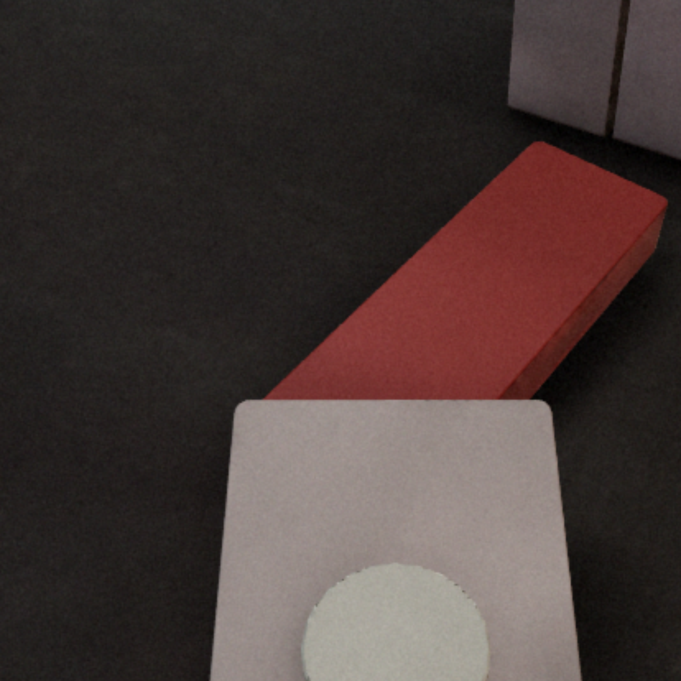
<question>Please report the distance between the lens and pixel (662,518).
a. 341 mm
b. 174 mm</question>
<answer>b. 174 mm</answer>
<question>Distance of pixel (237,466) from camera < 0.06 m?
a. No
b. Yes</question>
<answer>a. No</answer>
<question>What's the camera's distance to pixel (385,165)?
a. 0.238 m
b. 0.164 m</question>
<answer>a. 0.238 m</answer>
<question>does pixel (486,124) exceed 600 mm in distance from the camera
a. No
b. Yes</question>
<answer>a. No</answer>
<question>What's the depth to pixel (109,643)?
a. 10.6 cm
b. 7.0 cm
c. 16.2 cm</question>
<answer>c. 16.2 cm</answer>
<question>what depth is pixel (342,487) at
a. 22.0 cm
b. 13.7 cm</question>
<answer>b. 13.7 cm</answer>
